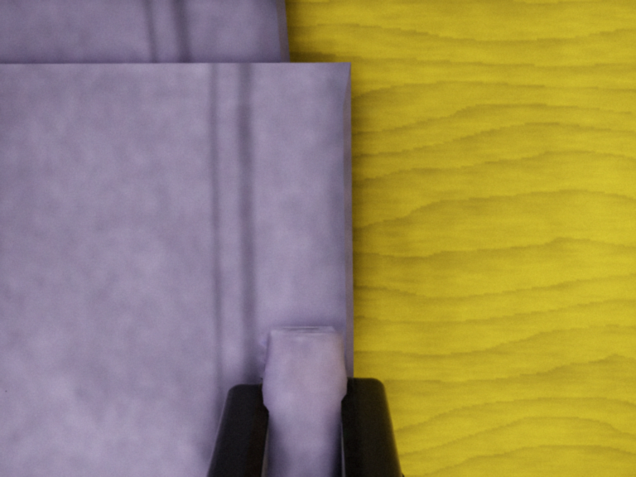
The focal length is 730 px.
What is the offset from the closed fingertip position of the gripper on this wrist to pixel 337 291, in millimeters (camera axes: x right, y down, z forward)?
(4, -22, -2)

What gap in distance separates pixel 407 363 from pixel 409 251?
0.74 inches

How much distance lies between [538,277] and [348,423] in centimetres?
4.6

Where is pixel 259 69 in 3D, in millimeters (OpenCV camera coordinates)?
(-8, -24, 102)

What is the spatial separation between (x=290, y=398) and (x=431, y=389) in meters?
0.036

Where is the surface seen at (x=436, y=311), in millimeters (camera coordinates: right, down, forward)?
(19, 12, 118)

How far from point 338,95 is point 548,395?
6.1 cm

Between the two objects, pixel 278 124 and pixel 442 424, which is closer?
pixel 278 124

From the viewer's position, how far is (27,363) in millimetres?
105

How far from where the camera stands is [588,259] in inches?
4.58

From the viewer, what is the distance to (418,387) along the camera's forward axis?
12.0 cm

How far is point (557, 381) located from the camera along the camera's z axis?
120 mm

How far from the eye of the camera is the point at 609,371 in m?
0.120

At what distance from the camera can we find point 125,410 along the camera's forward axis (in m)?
0.106

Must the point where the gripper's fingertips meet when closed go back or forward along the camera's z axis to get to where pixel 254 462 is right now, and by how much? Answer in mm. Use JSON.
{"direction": "back", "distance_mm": 24}

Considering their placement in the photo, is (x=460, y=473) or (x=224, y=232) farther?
(x=460, y=473)

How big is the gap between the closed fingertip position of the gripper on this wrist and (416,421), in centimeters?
2.4

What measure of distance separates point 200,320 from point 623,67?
0.073 metres

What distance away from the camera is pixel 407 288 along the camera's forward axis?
0.384 ft

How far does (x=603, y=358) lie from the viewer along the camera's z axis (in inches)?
4.70

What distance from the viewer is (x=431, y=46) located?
0.110 m

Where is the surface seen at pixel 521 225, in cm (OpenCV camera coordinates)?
(3.2, -0.2, 11.5)

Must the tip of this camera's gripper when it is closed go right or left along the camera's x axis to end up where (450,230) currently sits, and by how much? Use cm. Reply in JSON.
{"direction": "right", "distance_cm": 2.2}

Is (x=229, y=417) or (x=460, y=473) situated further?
(x=460, y=473)

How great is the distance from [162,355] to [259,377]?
0.56 inches
